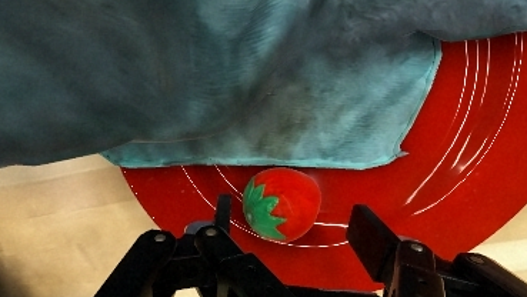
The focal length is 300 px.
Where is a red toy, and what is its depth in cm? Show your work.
Position in the image: (274, 214)
Edges: (242, 197), (318, 212)
Size in pixels = sqrt((318 - 242)**2 + (212 - 197)**2) = 77 px
True size ~ 4.3 cm
Depth = focal length * true size / size in pixels = 300 * 4.3 / 77 = 16.8 cm
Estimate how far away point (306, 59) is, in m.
0.16
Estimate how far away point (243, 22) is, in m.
0.13
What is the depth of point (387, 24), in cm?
14.5
